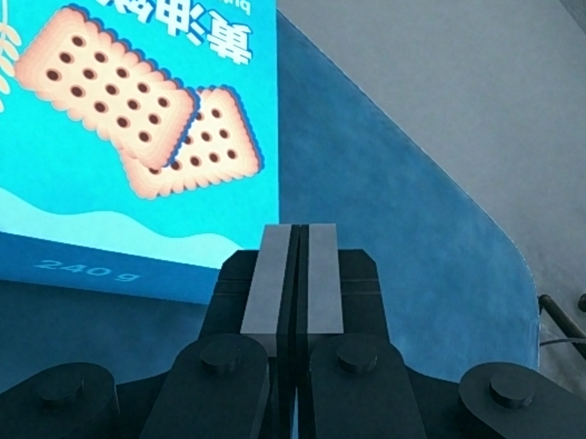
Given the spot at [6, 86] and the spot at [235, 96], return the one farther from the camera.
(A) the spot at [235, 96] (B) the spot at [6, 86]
A
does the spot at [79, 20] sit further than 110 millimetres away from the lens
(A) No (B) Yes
B
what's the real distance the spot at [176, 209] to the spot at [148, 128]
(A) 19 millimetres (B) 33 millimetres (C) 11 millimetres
B
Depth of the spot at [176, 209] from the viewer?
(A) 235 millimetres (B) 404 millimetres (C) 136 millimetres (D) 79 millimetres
A
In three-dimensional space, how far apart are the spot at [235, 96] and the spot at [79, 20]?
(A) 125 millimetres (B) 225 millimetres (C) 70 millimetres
C
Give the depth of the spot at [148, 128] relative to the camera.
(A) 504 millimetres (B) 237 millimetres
B
